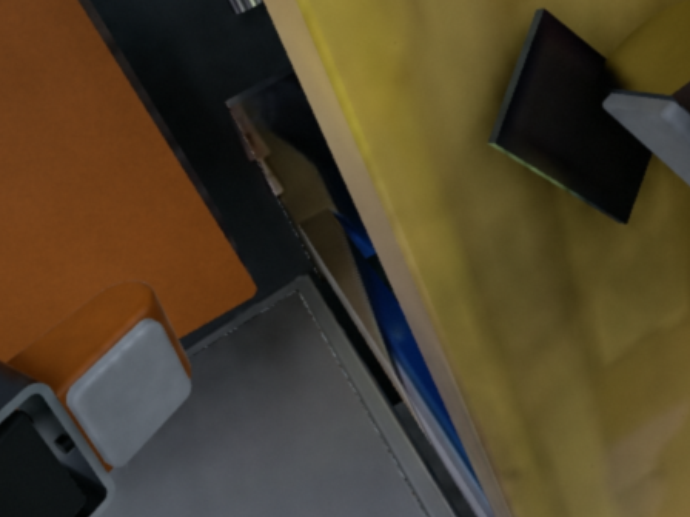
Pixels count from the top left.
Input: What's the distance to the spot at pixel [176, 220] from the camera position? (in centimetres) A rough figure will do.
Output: Around 67 cm
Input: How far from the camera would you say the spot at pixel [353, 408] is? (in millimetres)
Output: Around 935 mm
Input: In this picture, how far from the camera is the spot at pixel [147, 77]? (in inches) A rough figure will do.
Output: Around 35 in
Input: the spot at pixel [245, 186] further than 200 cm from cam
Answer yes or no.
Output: No
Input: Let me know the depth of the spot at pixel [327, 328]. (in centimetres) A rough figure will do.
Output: Around 105 cm
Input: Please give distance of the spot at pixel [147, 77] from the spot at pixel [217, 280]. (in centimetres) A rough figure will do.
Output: Around 33 cm
